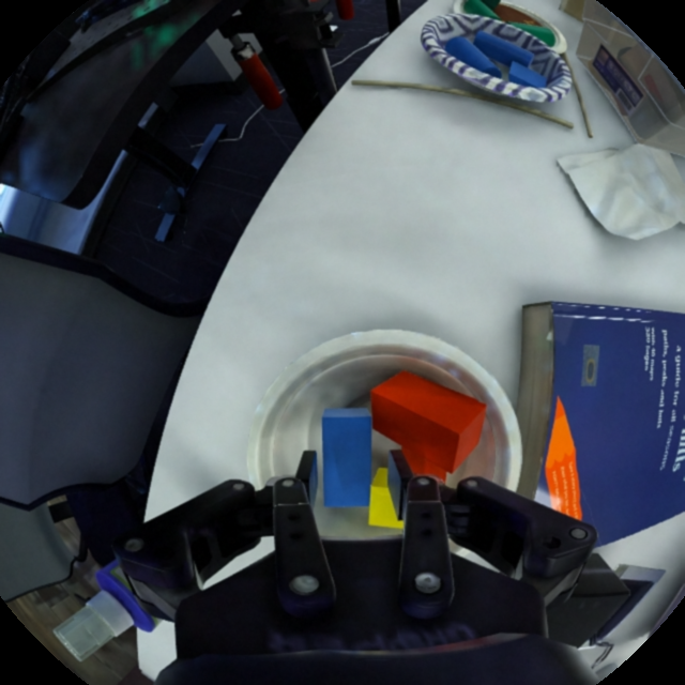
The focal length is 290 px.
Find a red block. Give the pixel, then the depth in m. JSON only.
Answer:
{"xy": [409, 411], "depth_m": 0.146}

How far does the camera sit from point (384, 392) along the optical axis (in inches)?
6.39

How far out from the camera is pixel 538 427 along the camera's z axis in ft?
0.488

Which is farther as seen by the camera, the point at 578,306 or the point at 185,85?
the point at 185,85

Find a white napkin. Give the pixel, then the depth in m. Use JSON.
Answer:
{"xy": [643, 208], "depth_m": 0.144}

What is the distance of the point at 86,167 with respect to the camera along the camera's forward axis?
82mm

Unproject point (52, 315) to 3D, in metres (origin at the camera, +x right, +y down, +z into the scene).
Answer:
(-0.286, -0.027, 0.188)

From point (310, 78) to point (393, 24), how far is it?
143mm

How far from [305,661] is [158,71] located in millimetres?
204

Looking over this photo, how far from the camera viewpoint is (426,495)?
90 millimetres

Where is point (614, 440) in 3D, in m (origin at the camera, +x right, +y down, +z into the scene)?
(0.181, 0.065, 0.128)

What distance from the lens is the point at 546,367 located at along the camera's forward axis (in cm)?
14.7

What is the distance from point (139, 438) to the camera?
459 mm

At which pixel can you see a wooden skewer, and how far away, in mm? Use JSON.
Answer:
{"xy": [442, 89], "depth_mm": 185}

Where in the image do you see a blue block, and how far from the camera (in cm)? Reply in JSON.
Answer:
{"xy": [349, 448], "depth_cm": 16.7}

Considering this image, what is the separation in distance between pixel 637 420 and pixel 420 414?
0.166 m

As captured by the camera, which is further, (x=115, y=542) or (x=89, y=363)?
(x=89, y=363)

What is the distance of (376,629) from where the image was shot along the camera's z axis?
0.037 m

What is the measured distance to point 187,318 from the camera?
382 mm

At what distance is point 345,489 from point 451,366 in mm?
98

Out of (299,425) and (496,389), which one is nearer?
(496,389)
